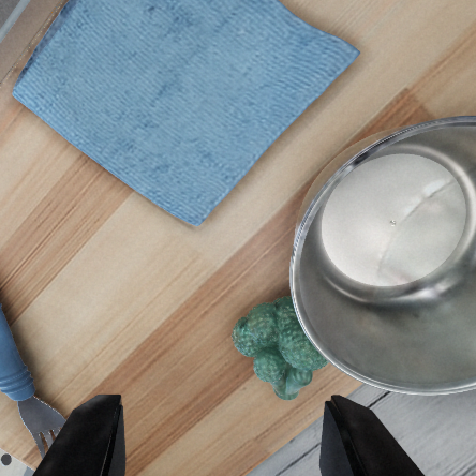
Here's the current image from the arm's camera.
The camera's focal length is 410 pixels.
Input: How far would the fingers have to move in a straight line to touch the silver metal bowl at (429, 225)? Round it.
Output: 15 cm.
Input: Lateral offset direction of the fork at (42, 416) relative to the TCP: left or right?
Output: Left.
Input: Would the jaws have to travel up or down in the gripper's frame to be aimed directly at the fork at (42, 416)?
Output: Down.
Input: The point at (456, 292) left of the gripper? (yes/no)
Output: No.
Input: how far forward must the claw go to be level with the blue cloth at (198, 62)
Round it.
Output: 10 cm.
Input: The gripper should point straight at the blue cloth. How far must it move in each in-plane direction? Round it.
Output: 1 cm left, 10 cm up.
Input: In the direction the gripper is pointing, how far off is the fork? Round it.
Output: 11 cm.
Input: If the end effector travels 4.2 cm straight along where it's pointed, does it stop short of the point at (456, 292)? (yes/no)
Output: Yes.
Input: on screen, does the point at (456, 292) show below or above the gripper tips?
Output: Above.
